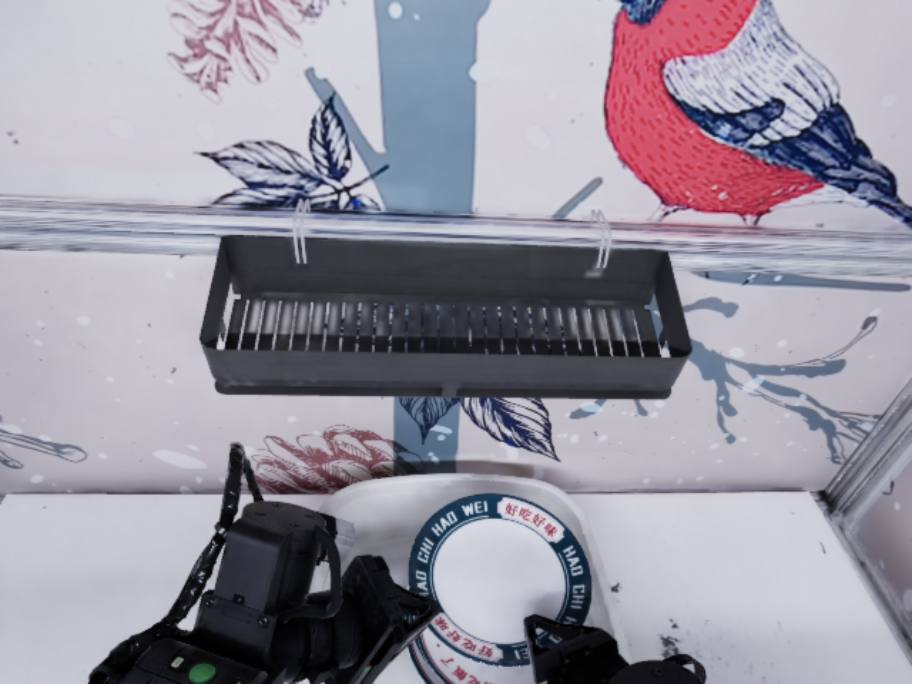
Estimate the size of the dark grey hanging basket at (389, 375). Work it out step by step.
True size ≈ 41.8 cm
Edges: (203, 314), (687, 328)
Apparent size = √((687 − 203)² + (328 − 314)²) = 484 px
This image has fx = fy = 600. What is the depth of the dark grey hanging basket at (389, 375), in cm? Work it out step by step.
Depth = focal length × true size / apparent size = 600 × 41.8 / 484 = 51.8 cm
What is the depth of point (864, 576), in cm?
81.0
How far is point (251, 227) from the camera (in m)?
0.523
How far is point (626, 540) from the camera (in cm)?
78.2
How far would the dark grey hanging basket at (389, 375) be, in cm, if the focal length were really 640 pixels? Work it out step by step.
Depth = focal length × true size / apparent size = 640 × 41.8 / 484 = 55.3 cm
